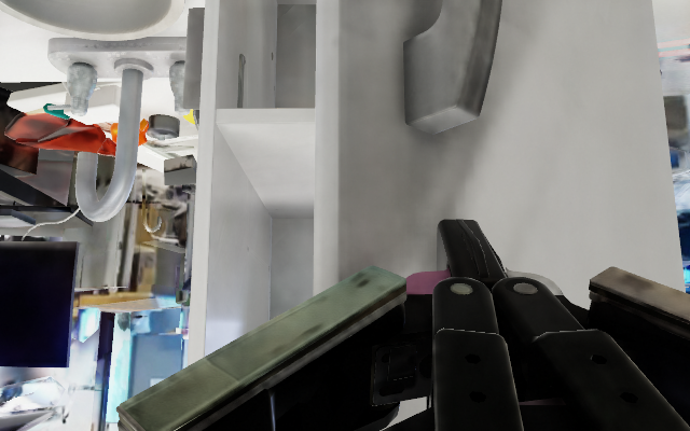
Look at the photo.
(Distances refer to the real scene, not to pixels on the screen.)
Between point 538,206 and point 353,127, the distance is 0.10 m.
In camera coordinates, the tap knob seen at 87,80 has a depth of 0.58 m.
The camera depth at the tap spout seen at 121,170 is 0.56 m.
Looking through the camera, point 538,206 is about 0.22 m away.
